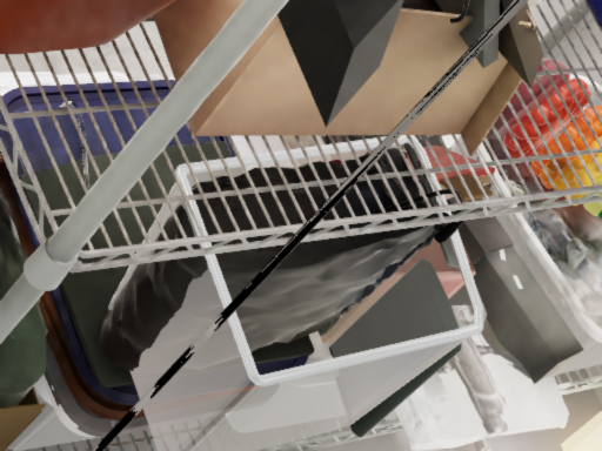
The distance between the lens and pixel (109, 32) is 1.99m.
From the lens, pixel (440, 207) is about 2.15m away.
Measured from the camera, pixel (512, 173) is 3.00m away.
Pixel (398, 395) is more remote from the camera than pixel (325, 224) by 0.39m.
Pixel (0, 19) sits 1.89m from the camera.
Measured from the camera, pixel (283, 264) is 2.17m away.
